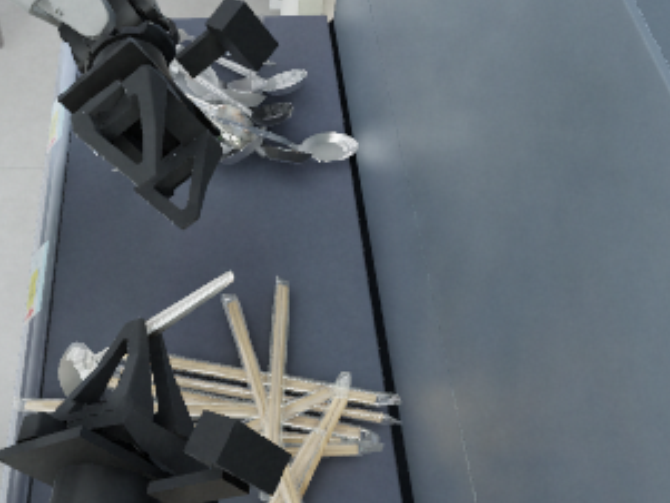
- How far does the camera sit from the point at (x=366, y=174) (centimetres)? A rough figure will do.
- The camera is 90 centimetres from the point at (x=366, y=174).
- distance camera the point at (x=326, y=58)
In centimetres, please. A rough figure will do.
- That's 105 centimetres.
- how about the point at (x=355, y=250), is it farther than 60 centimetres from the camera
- Yes
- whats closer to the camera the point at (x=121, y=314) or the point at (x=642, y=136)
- The point at (x=642, y=136) is closer to the camera.
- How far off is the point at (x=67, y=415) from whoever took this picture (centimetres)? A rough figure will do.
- Around 45 centimetres.
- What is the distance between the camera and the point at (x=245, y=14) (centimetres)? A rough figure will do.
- Looks like 58 centimetres.
